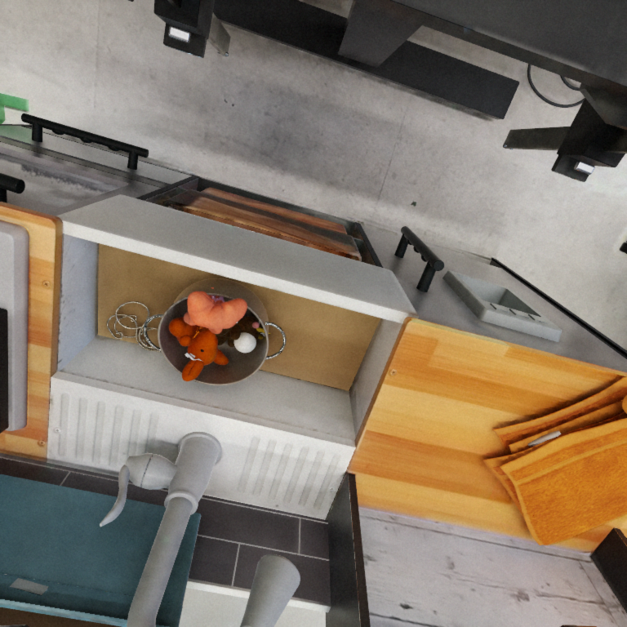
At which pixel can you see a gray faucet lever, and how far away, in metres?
(148, 473), 0.394 metres

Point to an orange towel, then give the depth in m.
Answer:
(566, 498), 0.455 m

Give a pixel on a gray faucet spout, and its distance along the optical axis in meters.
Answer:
[161,556], 0.330 meters

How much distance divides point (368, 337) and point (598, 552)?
39.5 cm

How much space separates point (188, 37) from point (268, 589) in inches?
14.92

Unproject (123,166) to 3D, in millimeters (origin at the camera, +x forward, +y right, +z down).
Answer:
(718, -328, -255)

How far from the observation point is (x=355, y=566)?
1.225 ft

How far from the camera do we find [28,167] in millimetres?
579

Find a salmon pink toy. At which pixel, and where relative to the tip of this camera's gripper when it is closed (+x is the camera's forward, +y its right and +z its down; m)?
[220, 312], offset (0.312, -0.084, -0.055)

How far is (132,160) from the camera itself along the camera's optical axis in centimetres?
70.9

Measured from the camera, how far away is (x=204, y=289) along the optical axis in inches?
16.73

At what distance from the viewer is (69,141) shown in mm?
779

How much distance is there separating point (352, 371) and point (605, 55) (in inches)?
16.17

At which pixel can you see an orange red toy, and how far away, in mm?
(198,344), 452 mm

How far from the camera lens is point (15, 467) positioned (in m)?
0.448

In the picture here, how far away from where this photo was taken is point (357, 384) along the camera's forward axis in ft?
1.726

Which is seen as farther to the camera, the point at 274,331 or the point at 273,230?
the point at 273,230

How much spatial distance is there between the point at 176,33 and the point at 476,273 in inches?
26.11

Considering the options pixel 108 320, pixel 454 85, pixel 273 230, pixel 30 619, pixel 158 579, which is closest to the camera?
pixel 158 579

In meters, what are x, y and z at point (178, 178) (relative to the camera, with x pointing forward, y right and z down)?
(0.758, -0.247, -0.247)

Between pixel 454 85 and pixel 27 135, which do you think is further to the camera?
pixel 454 85

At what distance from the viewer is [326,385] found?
0.555 metres
